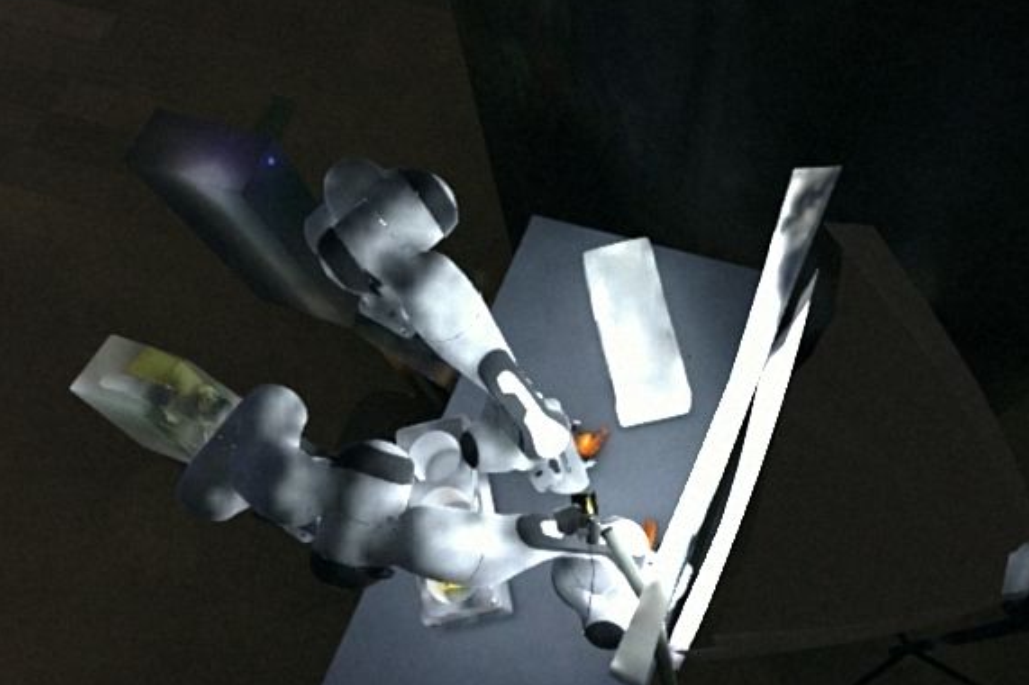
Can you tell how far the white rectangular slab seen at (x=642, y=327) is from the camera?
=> 1.53 m
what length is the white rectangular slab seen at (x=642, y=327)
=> 0.40 m
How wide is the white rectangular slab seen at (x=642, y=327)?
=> 0.15 m
